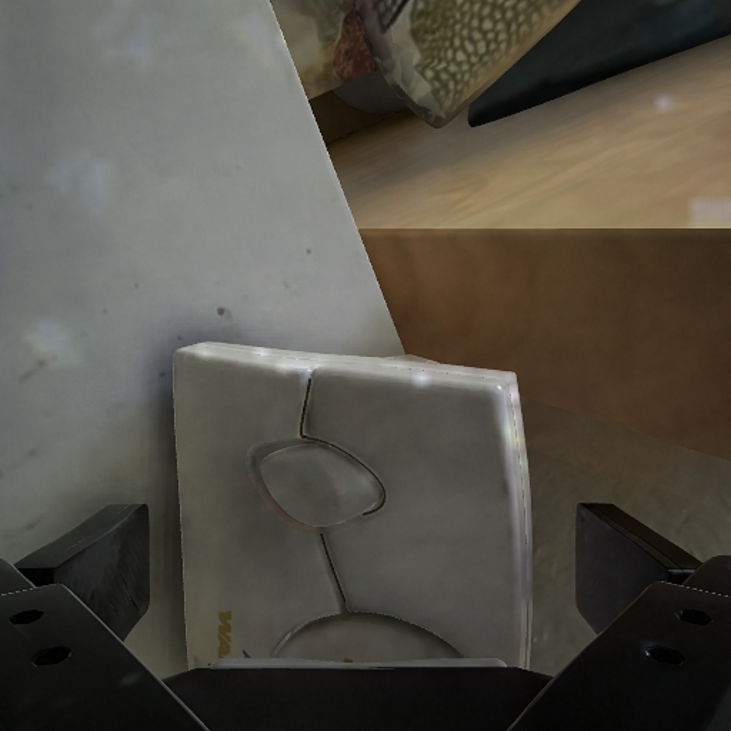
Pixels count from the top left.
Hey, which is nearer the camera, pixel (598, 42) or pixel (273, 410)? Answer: pixel (273, 410)
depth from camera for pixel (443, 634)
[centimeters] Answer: 11.3 cm
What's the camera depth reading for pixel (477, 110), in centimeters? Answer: 34.5 cm
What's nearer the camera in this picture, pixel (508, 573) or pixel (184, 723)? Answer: pixel (184, 723)
